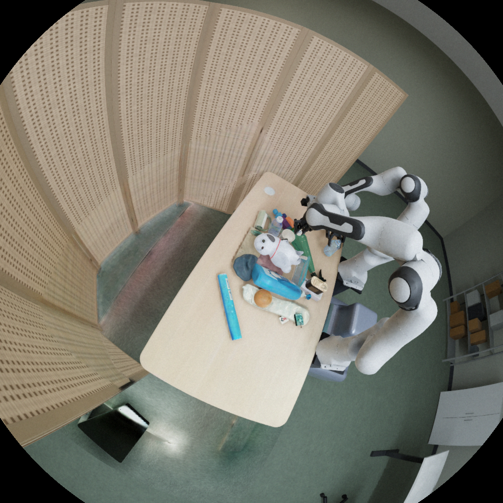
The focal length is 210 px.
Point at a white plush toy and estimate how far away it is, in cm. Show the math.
Location: (269, 246)
Edges: (259, 234), (297, 264)
Span in the image = sqrt((297 - 259)^2 + (264 - 234)^2) = 48 px
Real span ≈ 22.1 cm
Depth = focal length * real span / span in the image = 210 * 22.1 / 48 = 96.7 cm
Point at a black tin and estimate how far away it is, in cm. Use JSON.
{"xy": [319, 286], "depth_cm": 95.5}
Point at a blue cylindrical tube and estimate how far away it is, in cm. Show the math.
Location: (223, 286)
Edges: (220, 274), (237, 339)
Span in the image = sqrt((237 - 220)^2 + (339 - 274)^2) = 67 px
Real span ≈ 28.6 cm
Depth = focal length * real span / span in the image = 210 * 28.6 / 67 = 89.6 cm
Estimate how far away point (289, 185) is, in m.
1.37
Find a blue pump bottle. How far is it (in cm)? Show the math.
Location: (277, 283)
Edges: (252, 272), (300, 296)
Span in the image = sqrt((300 - 252)^2 + (296 - 272)^2) = 54 px
Real span ≈ 24.6 cm
Depth = focal length * real span / span in the image = 210 * 24.6 / 54 = 95.7 cm
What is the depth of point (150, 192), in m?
1.44
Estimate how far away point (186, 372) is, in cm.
70.1
